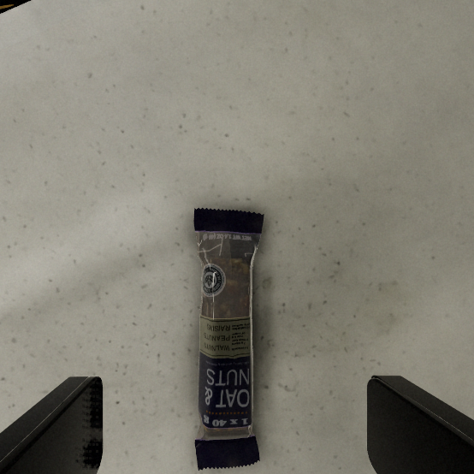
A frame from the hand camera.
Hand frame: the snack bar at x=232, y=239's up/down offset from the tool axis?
Up: 5.2 centimeters
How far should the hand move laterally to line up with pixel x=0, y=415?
Left: 13.7 centimeters
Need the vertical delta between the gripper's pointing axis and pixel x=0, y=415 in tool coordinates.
Down: 5.7 centimeters
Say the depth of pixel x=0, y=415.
14.2 centimeters
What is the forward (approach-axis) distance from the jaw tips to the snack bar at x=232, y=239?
8.7 centimeters
